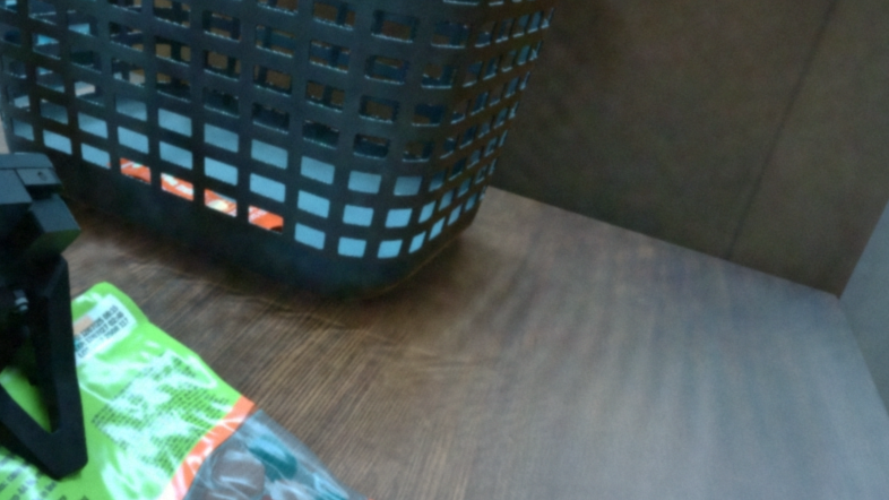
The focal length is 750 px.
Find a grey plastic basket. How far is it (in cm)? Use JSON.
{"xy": [230, 139], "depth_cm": 69.6}
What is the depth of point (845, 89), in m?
0.629
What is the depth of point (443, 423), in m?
0.425
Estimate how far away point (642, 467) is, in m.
0.421
